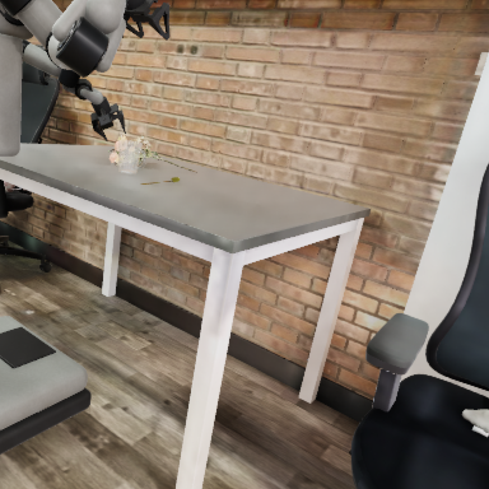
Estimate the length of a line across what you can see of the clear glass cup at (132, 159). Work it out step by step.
True size ≈ 10.4 cm
Opposite edges: (132, 141), (132, 174)
Apparent size = 174 - 141 = 33 px
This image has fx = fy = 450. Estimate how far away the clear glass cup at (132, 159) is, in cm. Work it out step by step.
Depth = focal length * true size / apparent size = 450 * 10.4 / 33 = 141.8 cm
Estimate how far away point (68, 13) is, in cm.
80.7
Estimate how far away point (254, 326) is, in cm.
188.5
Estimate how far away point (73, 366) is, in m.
1.394
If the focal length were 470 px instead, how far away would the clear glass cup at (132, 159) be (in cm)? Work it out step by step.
Depth = focal length * true size / apparent size = 470 * 10.4 / 33 = 148.1 cm
